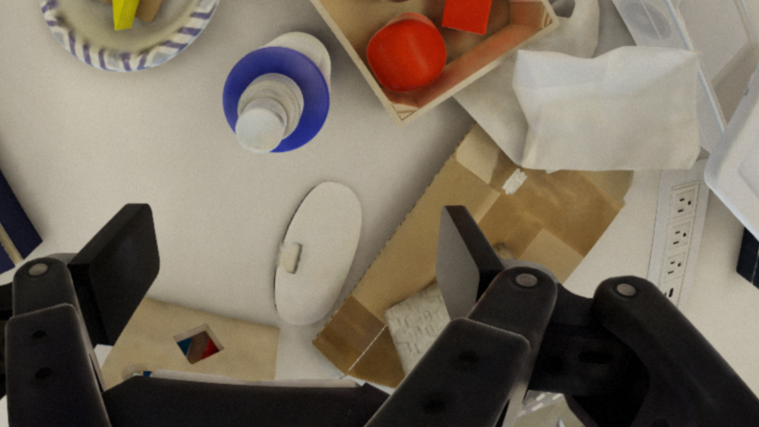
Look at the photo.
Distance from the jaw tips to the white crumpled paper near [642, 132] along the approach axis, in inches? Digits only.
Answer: 4.5
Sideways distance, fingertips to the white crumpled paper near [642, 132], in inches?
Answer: 7.8 to the right
